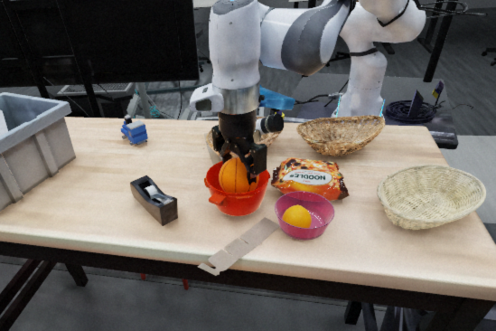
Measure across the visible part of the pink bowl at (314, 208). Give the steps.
True span ≈ 11.5 cm
Edge pixels: (276, 215), (334, 215)
Span in the image = 334 - 276 = 58 px
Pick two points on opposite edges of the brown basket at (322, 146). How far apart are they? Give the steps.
True span ≈ 18.5 cm
Edge pixels: (303, 138), (378, 134)
Span in the image = √((378 - 303)² + (138 - 134)²) = 75 px
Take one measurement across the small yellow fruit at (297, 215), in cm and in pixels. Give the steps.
True span ≈ 5.5 cm
Edge pixels: (285, 211), (311, 220)
Span in the image = √((311 - 285)² + (220 - 211)²) = 28 px
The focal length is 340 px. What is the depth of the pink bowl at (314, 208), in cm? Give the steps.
Distance = focal length × true span / span in the image = 340 × 11.5 / 58 = 67.4 cm
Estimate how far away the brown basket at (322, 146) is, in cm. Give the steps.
Distance = focal length × true span / span in the image = 340 × 18.5 / 75 = 83.9 cm
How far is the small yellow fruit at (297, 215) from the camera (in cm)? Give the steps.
Distance = focal length × true span / span in the image = 340 × 5.5 / 28 = 66.8 cm
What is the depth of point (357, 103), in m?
1.181
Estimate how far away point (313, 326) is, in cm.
160.8
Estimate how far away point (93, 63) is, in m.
1.935
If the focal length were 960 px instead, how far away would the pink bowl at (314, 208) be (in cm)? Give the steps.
Distance = focal length × true span / span in the image = 960 × 11.5 / 58 = 190.3 cm
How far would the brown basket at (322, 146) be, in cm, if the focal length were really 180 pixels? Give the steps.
Distance = focal length × true span / span in the image = 180 × 18.5 / 75 = 44.4 cm
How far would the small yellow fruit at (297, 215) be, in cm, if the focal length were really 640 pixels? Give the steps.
Distance = focal length × true span / span in the image = 640 × 5.5 / 28 = 125.7 cm
